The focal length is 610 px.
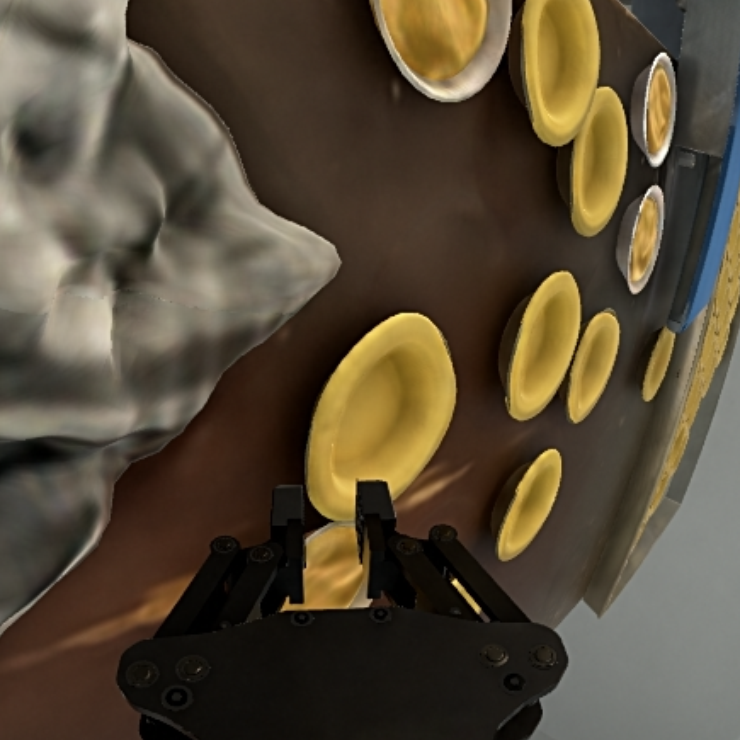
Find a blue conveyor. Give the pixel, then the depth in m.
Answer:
[739, 152], 0.423 m

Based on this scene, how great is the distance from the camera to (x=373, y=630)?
0.12m

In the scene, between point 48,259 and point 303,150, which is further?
point 303,150

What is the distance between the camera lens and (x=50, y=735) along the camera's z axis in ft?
0.53

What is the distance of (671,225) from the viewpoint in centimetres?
47.8

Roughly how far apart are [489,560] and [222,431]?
26.8 cm

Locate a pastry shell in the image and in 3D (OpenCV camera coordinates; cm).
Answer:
(405, 358), at (1.3, -0.4, 21.8)

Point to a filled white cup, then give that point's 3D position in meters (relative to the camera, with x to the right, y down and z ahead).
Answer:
(453, 28), at (0.029, -0.107, 0.171)

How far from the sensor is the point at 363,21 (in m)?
0.16

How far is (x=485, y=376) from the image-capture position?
287mm

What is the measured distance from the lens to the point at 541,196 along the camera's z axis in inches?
10.80

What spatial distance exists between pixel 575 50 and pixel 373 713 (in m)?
0.27

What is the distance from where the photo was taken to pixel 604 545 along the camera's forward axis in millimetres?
705

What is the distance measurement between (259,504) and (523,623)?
104mm

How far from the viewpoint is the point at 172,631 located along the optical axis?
11.9cm

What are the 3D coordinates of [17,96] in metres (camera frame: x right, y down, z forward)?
(-0.054, -0.042, 0.077)

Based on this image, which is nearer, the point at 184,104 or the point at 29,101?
the point at 29,101

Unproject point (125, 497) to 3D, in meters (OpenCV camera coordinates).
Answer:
(-0.066, 0.036, 0.155)

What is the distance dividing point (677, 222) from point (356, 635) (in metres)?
0.50

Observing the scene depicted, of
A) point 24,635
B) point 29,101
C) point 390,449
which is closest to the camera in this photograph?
point 29,101

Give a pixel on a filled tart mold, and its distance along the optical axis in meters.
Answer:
(650, 121), 0.330 meters
